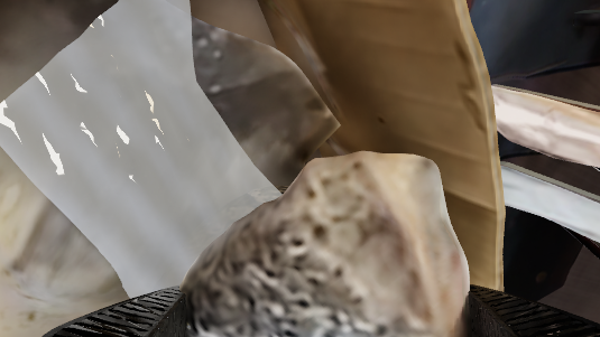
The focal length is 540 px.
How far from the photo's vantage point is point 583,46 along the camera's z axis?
1.259 metres

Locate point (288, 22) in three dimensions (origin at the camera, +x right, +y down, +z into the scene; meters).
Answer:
(-0.005, -0.073, 0.271)

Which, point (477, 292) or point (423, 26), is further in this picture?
point (423, 26)

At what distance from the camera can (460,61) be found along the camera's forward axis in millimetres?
196

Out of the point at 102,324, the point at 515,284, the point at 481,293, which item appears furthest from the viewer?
the point at 515,284

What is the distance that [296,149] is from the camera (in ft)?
0.937

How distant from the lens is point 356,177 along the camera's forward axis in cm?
16.7

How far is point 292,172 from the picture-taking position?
0.284m

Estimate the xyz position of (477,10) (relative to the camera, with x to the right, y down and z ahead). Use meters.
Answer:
(0.349, -0.311, 1.057)

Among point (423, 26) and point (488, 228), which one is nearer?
point (423, 26)

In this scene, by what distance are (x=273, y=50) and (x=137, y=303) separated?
13.8cm

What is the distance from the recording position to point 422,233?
6.15 inches

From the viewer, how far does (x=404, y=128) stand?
0.249m

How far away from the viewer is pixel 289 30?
275mm

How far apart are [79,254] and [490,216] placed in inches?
6.63

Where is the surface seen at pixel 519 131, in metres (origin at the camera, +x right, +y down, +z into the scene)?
(0.442, -0.075, 1.081)

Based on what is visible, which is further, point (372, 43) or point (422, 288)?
point (372, 43)

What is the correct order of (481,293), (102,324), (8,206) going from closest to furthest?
(102,324) < (481,293) < (8,206)

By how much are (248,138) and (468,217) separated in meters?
0.111

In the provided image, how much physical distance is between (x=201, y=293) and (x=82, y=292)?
0.224ft

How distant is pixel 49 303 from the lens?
195mm

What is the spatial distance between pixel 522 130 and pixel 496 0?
265 millimetres
